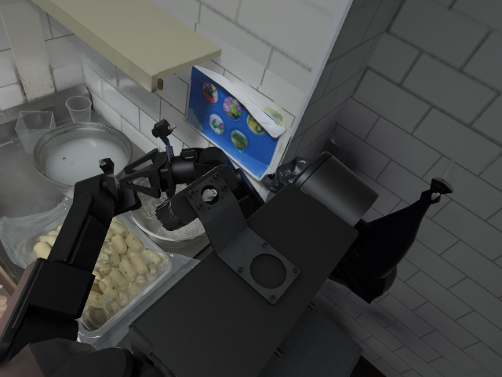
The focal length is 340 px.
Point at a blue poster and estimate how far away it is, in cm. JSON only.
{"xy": [221, 114], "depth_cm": 84.0}
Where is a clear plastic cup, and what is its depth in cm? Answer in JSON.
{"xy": [82, 115], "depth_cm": 112.1}
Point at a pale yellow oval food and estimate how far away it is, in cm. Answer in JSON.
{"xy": [131, 274], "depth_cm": 83.9}
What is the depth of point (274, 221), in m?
0.402
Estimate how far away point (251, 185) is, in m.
0.726
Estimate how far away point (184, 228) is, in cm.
103.2
